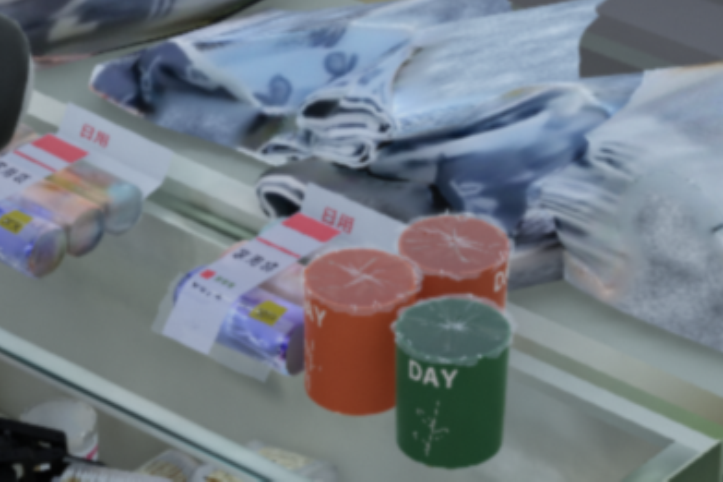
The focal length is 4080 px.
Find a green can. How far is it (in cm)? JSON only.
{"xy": [458, 357], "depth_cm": 268.6}
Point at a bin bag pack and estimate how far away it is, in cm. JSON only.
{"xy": [45, 205], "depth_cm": 294.7}
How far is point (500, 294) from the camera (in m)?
2.812
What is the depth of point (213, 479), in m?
3.011
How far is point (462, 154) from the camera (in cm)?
293.7
